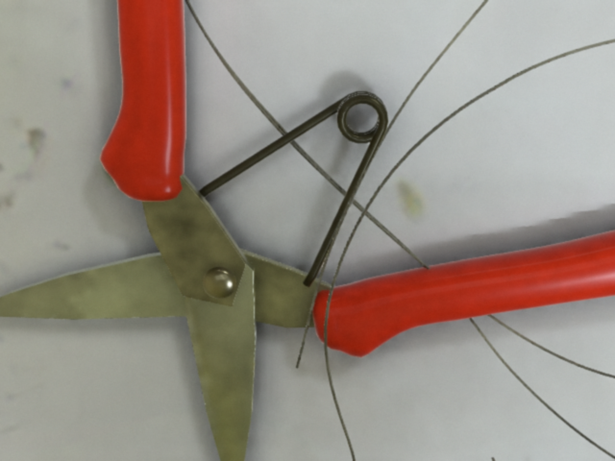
The surface at column 447, row 19 lies at roughly 207 mm from the camera.
From the lens, the surface at column 243, row 268 is about 220 mm away.
The distance between the camera and the surface at column 93, row 249 comes out to 227 mm.
The surface at column 312, row 6 has a depth from the camera of 206 mm.
